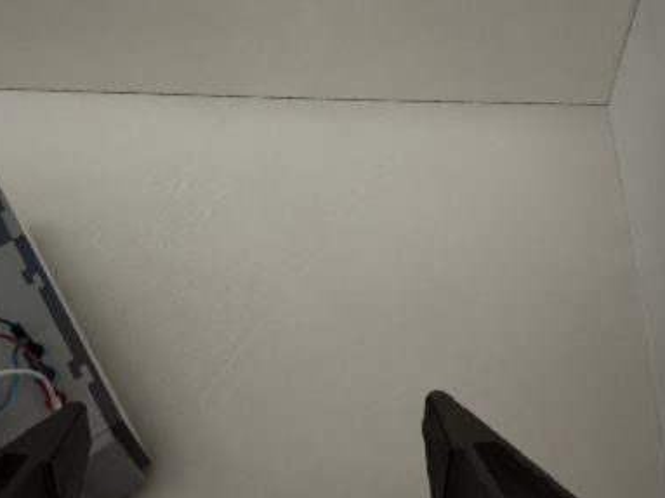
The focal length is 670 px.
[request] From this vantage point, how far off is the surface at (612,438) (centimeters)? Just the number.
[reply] 49.7
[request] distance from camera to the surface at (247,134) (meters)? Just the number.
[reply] 0.729
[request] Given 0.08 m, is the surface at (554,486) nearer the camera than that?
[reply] nope
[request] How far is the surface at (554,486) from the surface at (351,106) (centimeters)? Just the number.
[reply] 67.1
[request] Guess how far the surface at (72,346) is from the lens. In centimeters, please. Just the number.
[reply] 46.4
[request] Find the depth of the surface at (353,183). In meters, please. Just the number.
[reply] 0.673
